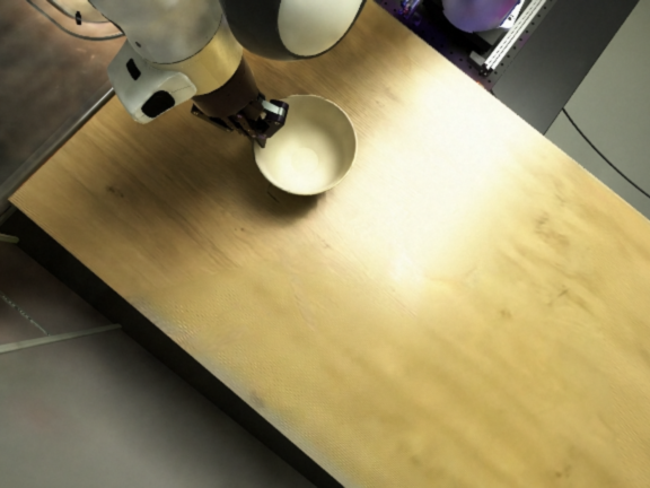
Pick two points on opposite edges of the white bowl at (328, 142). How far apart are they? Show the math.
True span: about 15.0 cm
Edges: (277, 188), (336, 105)
Span in pixels = sqrt((336 - 277)^2 + (188 - 105)^2) = 102 px
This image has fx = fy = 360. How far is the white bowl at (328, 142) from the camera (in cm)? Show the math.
Distance = focal length * true span / span in pixels = 360 * 15.0 / 102 = 52.9 cm
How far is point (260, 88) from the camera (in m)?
0.591
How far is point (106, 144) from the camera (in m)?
0.562
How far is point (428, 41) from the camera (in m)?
0.764
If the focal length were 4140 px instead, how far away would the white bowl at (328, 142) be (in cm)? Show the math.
Distance = focal length * true span / span in pixels = 4140 * 15.0 / 102 = 608.8 cm
